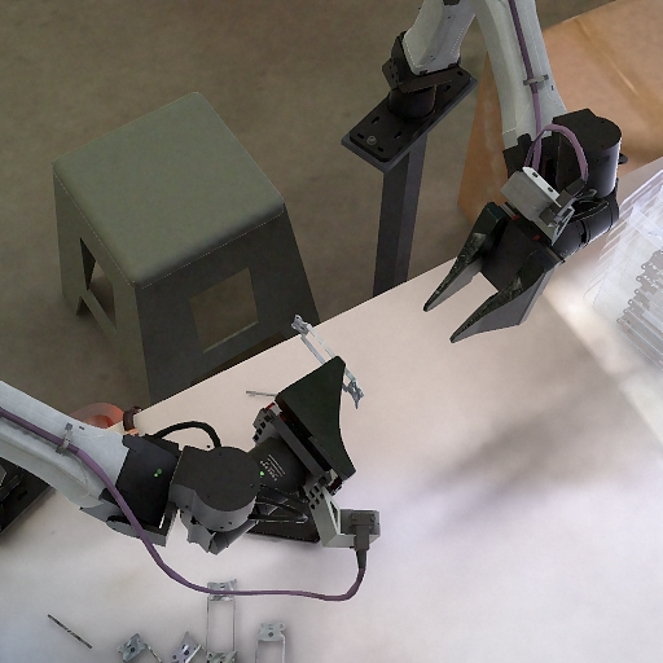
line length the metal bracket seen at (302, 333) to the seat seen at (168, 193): 3 ft
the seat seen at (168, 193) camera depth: 6 ft
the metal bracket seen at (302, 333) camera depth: 4 ft
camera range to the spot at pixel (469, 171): 7 ft
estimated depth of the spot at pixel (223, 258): 6 ft
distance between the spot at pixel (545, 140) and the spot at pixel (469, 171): 4 ft
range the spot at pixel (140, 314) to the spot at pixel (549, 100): 3 ft
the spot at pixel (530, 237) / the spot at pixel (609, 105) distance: 3 ft
